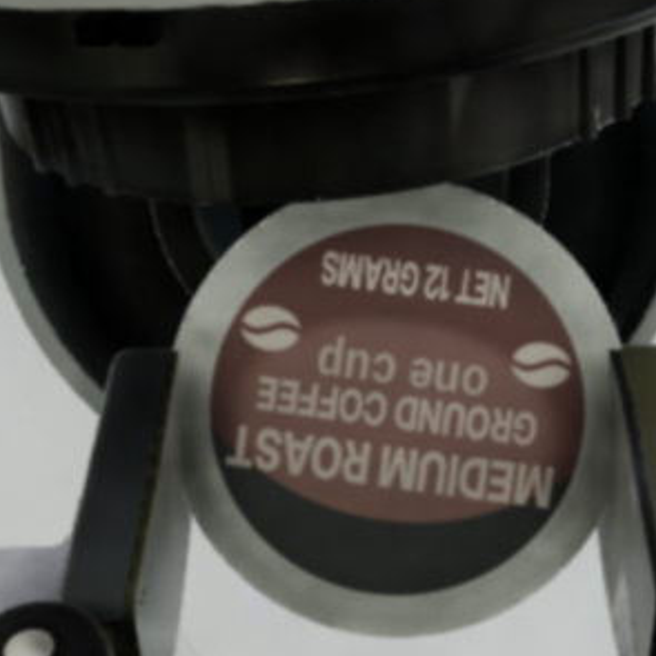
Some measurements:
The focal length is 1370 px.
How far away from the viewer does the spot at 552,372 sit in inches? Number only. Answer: 5.7
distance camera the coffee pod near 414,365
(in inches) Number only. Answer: 5.7
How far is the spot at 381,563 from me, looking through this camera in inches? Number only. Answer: 5.9
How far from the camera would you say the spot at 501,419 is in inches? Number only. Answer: 5.8
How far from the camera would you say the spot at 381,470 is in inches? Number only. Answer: 5.8
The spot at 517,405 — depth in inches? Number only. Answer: 5.7
